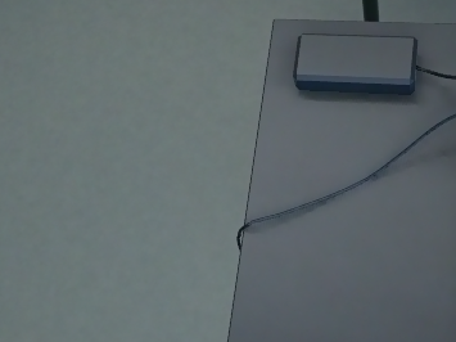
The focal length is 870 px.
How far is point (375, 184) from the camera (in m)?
0.979
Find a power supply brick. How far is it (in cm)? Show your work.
Pixel: (325, 67)
Edges: (294, 62), (416, 65)
Size in pixels = sqrt((416 - 294)**2 + (65 - 62)**2) = 122 px
Physical size ~ 13.9 cm
Depth = focal length * physical size / size in pixels = 870 * 13.9 / 122 = 99.1 cm
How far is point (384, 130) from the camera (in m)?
0.999
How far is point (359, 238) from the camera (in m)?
0.962
